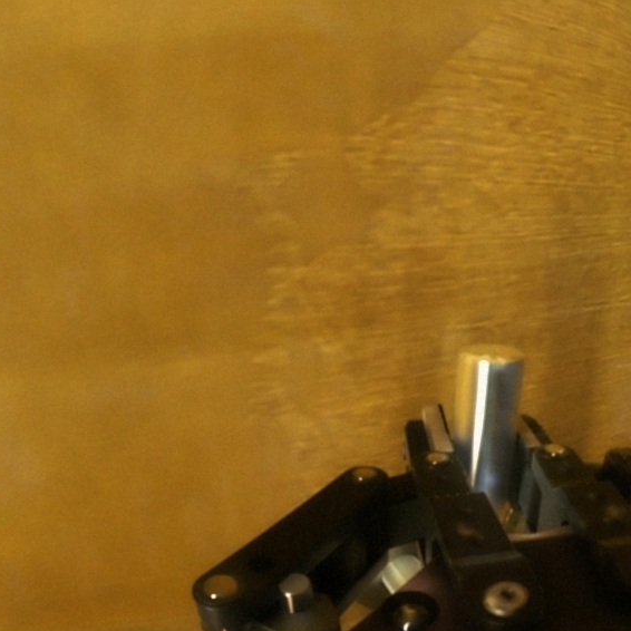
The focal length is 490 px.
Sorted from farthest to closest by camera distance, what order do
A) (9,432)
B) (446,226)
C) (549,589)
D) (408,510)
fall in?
1. (446,226)
2. (9,432)
3. (408,510)
4. (549,589)

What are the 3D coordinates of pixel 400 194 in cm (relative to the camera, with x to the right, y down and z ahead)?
(2.9, -4.2, 16.4)

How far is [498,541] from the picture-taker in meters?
0.076

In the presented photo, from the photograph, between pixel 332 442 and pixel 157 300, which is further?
pixel 332 442

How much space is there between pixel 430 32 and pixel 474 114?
0.035m

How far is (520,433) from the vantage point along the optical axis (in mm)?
130

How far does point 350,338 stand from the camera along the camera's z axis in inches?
6.68

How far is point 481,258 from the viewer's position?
179mm

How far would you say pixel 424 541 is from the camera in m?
0.115

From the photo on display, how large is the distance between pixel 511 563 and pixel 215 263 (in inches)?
4.66

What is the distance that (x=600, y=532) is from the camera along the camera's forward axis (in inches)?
2.86

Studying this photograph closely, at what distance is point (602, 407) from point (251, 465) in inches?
7.00

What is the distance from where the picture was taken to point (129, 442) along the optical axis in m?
0.155

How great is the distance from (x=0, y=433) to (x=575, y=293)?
0.236 meters

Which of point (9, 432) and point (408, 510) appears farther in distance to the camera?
point (9, 432)

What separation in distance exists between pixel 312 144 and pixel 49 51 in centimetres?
9.2

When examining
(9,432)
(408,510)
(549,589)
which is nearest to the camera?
(549,589)

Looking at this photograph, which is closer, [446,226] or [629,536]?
[629,536]

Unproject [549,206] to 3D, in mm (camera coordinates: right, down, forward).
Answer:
(96, -45, 184)

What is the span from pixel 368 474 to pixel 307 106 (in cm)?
11.2

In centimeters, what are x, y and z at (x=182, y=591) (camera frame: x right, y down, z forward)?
(-5.6, 11.0, 17.1)

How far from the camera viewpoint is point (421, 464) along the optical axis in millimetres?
114

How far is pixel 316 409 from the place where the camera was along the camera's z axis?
0.172m
